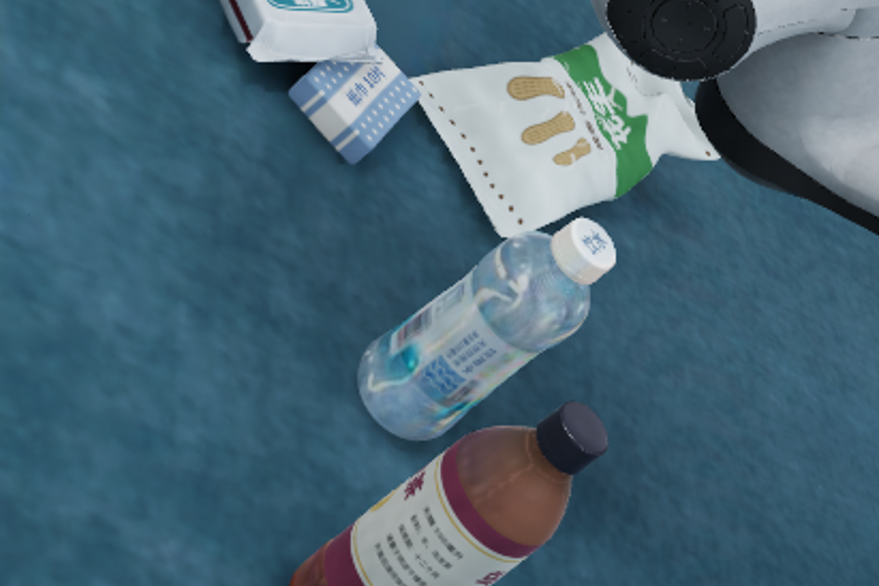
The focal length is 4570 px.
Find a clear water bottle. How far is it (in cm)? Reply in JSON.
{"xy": [433, 362], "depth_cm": 232.7}
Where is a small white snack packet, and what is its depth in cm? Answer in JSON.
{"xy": [313, 20], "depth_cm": 246.3}
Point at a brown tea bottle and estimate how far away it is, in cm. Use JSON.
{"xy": [484, 473], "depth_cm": 215.3}
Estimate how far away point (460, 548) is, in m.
2.164
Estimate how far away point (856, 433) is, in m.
2.659
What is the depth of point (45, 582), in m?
2.126
